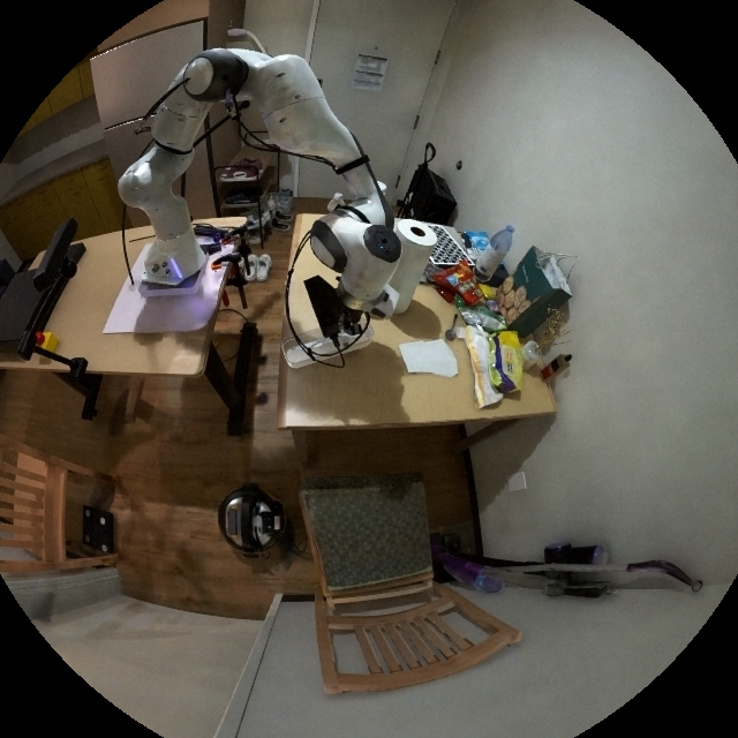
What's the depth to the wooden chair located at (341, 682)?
That's 13.5 in.
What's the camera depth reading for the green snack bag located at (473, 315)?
36.6 in, roughly.
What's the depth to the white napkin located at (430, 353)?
33.9 in, roughly.
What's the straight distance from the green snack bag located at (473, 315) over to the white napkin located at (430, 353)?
Looks like 8.9 in.
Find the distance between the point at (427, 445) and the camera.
Maybe 59.9 in.
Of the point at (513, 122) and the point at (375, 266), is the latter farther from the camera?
No.
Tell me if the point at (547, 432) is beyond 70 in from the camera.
No.
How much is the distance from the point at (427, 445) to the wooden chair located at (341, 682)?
About 49.5 in apart.
